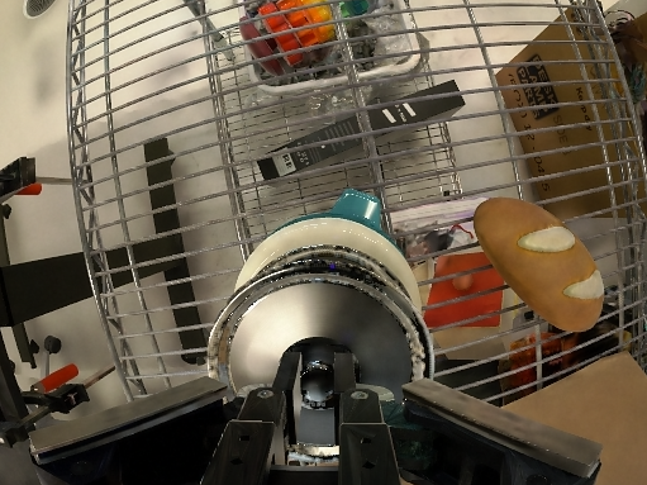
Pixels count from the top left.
> Required end-effector translation to the brown bread loaf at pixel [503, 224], in millimetres? Reply in plain English.
That's 120 mm right, 62 mm up and 85 mm forward.
